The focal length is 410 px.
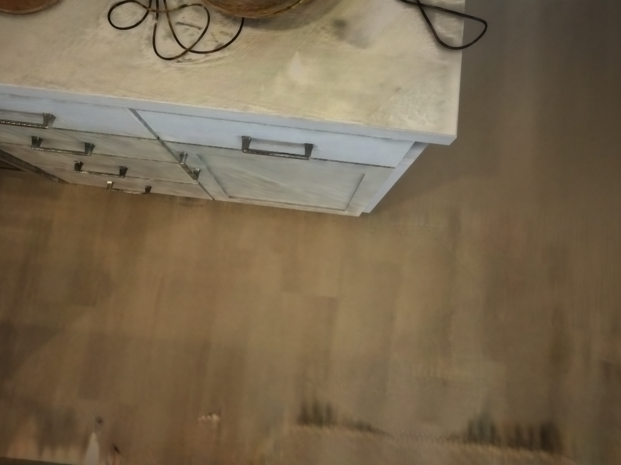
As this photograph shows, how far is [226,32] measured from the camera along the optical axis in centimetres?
71.0

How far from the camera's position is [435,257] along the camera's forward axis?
5.284 ft

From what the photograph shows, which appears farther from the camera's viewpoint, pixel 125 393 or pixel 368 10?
pixel 125 393

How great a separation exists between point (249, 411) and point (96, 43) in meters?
1.281

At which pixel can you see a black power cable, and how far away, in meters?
(230, 42), 0.703 meters

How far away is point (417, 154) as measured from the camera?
88.3cm

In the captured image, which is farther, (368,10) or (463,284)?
(463,284)

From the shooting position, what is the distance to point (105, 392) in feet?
4.930

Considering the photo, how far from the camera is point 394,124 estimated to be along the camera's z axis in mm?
693

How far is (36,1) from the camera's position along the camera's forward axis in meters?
0.702

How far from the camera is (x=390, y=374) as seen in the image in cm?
153.9

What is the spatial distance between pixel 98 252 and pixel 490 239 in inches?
60.71

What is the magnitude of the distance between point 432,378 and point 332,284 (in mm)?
517

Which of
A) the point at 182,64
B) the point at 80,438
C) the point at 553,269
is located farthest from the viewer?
the point at 553,269

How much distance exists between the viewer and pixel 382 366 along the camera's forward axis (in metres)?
1.542

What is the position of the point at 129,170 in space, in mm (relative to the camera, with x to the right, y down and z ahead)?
(-540, -186, 1216)

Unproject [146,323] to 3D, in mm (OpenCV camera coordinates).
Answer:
(-623, 347, 1543)

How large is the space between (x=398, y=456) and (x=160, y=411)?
890 mm
